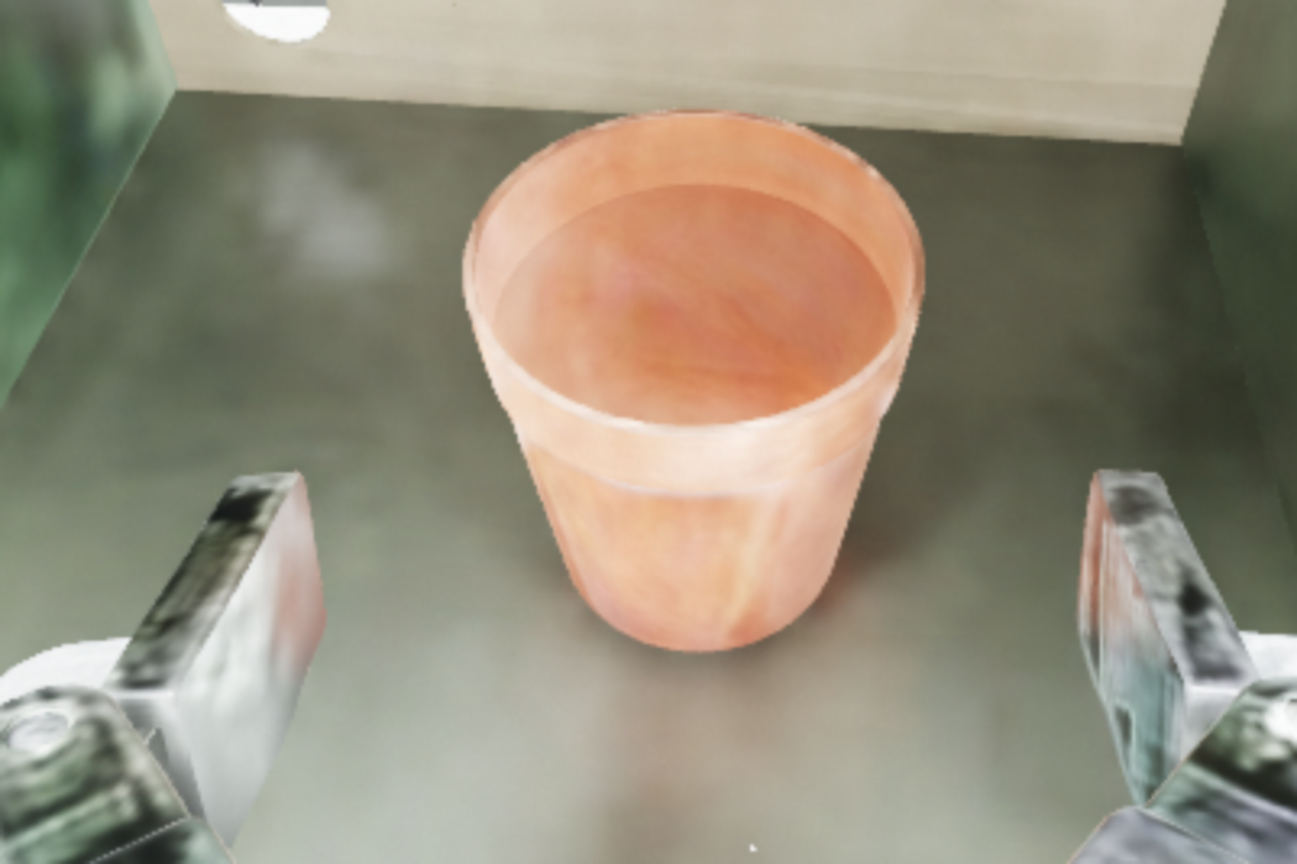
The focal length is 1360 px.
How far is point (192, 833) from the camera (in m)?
0.092
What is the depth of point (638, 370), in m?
0.283
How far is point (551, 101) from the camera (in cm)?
37.6
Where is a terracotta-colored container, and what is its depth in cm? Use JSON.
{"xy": [732, 244], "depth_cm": 26.6}
